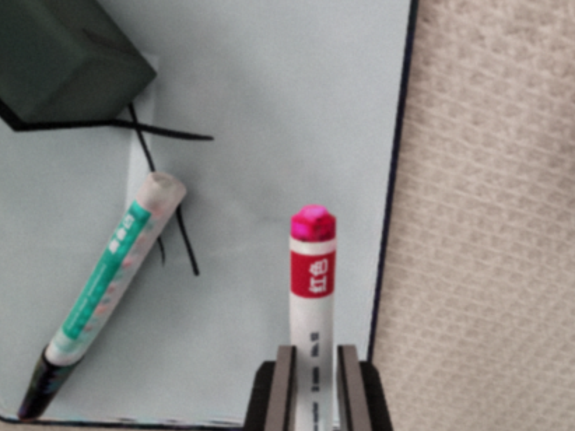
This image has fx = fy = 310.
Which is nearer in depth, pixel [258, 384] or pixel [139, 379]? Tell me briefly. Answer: Pixel [258, 384], I think.
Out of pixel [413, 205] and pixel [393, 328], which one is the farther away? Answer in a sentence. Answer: It's pixel [393, 328].
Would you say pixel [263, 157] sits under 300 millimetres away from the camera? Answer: yes
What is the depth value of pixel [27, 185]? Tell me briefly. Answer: 157 millimetres or so.
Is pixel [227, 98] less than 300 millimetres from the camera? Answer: yes
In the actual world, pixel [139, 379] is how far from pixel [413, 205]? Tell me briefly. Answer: Estimated: 181 millimetres.
